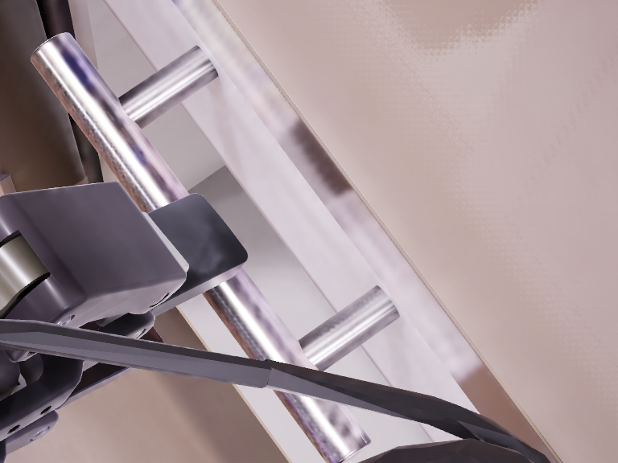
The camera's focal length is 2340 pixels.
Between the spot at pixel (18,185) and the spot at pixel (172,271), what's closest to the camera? spot at pixel (172,271)
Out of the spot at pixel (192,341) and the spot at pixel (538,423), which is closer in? spot at pixel (538,423)
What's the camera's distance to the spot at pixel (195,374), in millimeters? 395
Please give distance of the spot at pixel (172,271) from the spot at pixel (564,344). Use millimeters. 90
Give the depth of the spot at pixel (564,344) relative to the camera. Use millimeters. 449
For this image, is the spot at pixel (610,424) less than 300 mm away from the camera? No.
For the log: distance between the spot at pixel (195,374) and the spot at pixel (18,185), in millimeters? 722
